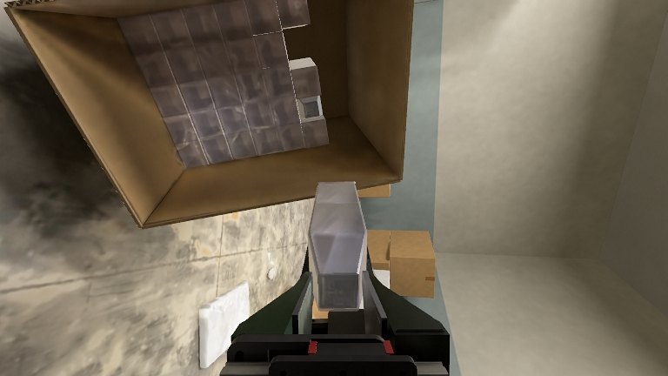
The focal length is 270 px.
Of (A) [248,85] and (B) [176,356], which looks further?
(B) [176,356]

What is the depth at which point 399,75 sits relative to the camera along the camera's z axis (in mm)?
353

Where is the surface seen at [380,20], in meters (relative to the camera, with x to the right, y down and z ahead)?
(0.068, -0.244, 0.397)

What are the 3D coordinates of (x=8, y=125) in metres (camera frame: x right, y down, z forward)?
(-0.413, -0.079, 0.346)

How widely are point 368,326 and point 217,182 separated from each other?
15.51 inches

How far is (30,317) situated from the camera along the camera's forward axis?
366mm

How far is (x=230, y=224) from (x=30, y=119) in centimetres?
49.5

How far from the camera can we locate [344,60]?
65.8 centimetres

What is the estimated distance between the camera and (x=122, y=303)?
48.8 cm

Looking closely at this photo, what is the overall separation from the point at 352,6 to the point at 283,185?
393mm

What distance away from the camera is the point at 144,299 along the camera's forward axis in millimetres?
532

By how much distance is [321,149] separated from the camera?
0.539 meters

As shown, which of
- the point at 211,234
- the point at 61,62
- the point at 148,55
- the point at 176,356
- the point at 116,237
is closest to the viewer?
the point at 61,62

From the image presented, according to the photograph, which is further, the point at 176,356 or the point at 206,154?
the point at 176,356

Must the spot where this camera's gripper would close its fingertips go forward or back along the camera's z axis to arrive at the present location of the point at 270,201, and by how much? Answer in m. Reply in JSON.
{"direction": "forward", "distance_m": 0.206}

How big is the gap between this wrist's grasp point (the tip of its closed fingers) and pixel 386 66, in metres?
0.330

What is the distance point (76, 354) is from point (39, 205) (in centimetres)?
23.4

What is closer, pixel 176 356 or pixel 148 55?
pixel 148 55

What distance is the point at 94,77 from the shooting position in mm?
346

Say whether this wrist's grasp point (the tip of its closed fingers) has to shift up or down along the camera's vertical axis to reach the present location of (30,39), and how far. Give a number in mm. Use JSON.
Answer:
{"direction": "up", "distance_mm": 217}

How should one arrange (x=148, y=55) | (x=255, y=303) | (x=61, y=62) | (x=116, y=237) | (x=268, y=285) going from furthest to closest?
(x=268, y=285) → (x=255, y=303) → (x=116, y=237) → (x=148, y=55) → (x=61, y=62)

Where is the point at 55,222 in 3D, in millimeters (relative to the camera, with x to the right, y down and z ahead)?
(-401, 49, 393)

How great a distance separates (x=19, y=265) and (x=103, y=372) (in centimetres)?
23.1

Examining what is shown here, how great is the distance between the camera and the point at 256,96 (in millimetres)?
498

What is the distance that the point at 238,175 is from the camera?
1.590 feet

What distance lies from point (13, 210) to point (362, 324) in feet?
1.504

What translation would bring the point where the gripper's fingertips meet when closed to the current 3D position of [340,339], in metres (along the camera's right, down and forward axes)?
(-0.001, -0.012, -0.083)
